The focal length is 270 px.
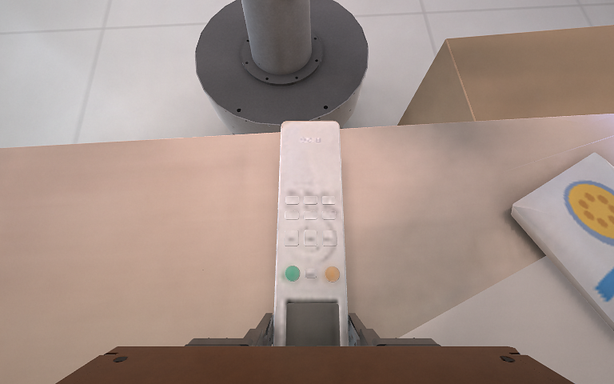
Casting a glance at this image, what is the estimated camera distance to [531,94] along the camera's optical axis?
1.847ft

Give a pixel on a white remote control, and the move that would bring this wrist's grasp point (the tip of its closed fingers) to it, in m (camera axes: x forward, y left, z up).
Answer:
[313, 226], offset (0.005, -0.002, 0.066)

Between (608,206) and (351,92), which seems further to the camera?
(351,92)

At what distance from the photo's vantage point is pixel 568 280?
0.731 ft

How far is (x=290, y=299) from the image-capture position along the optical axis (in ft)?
0.560

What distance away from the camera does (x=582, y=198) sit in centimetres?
22.4

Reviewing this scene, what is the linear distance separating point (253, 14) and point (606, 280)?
74.3 cm

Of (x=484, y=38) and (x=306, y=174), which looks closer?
(x=306, y=174)

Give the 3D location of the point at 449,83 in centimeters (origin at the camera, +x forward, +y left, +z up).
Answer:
(61.5, -32.7, 24.8)

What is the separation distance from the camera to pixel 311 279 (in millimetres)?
175

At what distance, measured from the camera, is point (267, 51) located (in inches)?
28.49

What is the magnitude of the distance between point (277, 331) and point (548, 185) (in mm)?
257

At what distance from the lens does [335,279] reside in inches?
6.83

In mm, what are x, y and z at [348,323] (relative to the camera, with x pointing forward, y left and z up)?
(169, -26, -83)

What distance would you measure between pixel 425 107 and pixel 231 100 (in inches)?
21.48

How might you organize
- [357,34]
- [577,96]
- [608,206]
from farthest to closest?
[357,34] > [577,96] > [608,206]

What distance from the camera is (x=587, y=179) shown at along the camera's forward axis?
23.3 cm

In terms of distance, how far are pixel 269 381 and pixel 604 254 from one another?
27.3 centimetres
